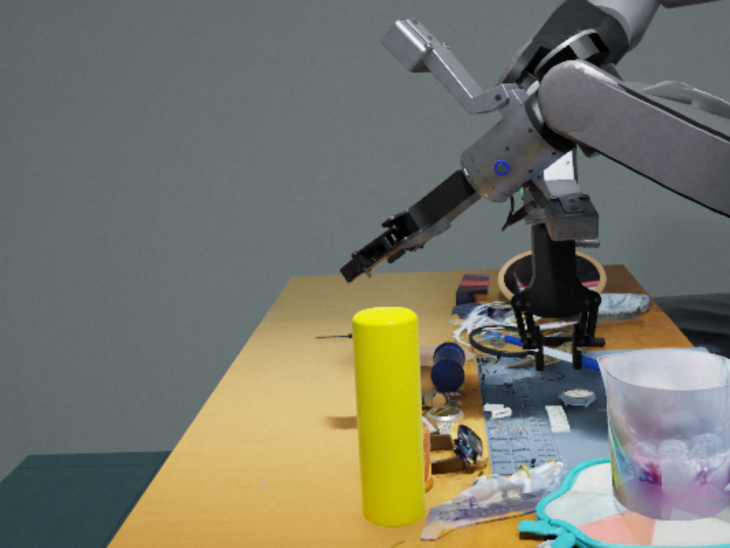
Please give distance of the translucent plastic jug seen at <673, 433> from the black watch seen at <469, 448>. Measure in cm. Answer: 21.4
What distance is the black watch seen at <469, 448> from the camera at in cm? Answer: 88.4
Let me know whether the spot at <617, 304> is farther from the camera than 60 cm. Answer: yes
